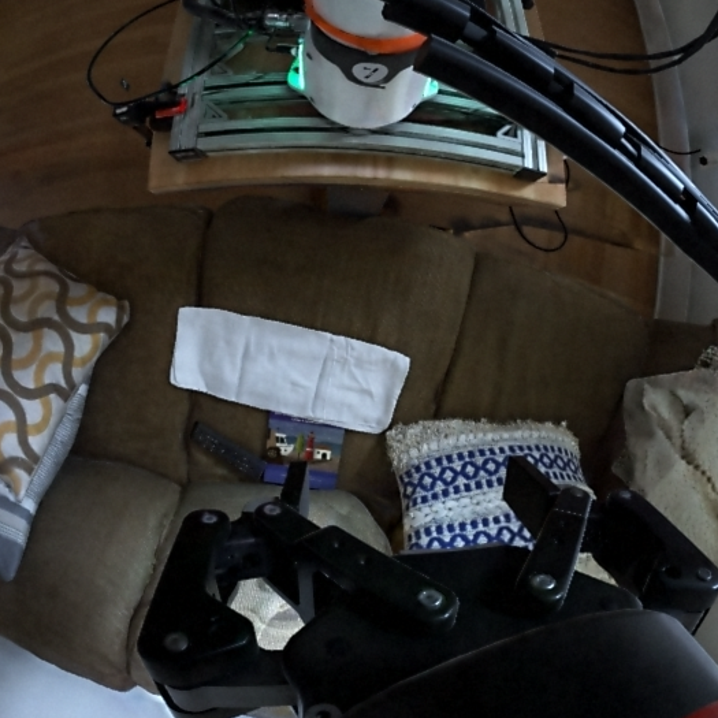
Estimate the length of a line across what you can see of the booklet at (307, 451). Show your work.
Real span ≈ 15.6 cm
Endpoints: (266, 445), (340, 457)
Span in the image = √((340 - 266)² + (457 - 445)²) = 75 px
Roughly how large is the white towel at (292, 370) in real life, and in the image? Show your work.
Real span ≈ 46.7 cm
Endpoints: (175, 344), (399, 394)
Span in the image = √((399 - 175)² + (394 - 344)²) = 230 px
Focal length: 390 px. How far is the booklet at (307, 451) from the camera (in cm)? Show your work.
Depth = focal length × real span / span in the image = 390 × 15.6 / 75 = 81.1 cm
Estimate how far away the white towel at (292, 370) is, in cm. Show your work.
Depth = focal length × real span / span in the image = 390 × 46.7 / 230 = 79.2 cm
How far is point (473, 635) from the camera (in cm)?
6.3
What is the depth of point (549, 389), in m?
0.772
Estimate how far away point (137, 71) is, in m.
0.979
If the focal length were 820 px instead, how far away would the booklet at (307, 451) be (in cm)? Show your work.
Depth = focal length × real span / span in the image = 820 × 15.6 / 75 = 170.6 cm
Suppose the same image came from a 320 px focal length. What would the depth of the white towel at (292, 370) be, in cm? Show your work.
Depth = focal length × real span / span in the image = 320 × 46.7 / 230 = 65.0 cm
